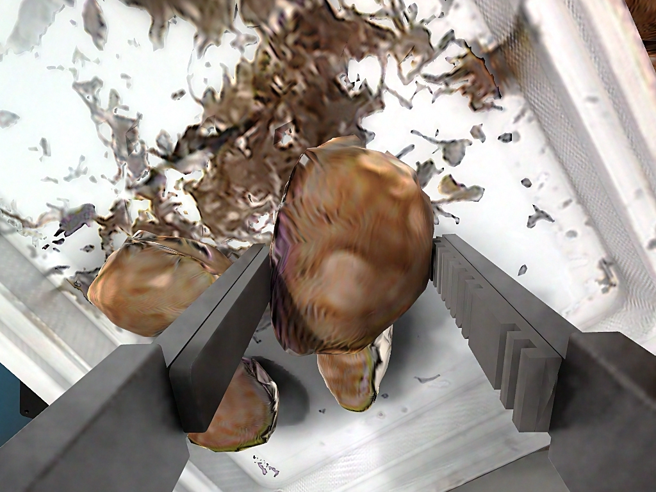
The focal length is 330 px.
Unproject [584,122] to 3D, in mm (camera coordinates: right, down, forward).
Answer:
(99, -48, 127)

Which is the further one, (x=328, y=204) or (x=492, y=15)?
(x=492, y=15)

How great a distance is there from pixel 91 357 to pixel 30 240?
0.235 ft

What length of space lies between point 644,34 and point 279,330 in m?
0.180

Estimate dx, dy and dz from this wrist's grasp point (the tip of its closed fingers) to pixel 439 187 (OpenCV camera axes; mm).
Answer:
(47, -33, 64)

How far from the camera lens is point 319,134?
0.149m

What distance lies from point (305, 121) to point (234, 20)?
0.053 meters

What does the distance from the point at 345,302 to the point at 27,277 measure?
191 millimetres

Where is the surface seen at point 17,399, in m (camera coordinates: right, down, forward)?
(-1.190, 0.588, 1.261)

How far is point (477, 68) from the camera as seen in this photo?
0.142 meters

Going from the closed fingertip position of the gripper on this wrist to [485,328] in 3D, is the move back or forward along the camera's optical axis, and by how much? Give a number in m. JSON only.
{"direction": "back", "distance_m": 0.041}

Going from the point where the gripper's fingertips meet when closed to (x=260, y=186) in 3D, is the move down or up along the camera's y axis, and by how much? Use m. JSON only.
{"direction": "up", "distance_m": 0.033}

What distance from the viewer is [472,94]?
0.477 ft

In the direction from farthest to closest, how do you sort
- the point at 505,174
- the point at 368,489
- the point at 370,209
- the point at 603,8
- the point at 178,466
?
the point at 368,489 → the point at 505,174 → the point at 603,8 → the point at 370,209 → the point at 178,466

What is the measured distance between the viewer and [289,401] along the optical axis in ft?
0.665

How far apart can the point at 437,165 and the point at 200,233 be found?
124 millimetres

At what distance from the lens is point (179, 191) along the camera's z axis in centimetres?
16.8

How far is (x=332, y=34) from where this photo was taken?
0.450ft

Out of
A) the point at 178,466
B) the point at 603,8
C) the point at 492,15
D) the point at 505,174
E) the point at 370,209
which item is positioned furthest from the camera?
the point at 505,174

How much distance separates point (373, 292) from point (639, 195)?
0.135 meters

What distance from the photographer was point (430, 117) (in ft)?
0.494

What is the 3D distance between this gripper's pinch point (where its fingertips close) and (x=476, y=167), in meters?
0.097

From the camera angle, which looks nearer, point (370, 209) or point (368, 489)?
point (370, 209)

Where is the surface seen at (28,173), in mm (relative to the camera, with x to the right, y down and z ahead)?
(-153, -37, 168)

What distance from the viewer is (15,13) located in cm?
14.8

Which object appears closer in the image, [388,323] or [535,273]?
[388,323]

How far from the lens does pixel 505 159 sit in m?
0.155
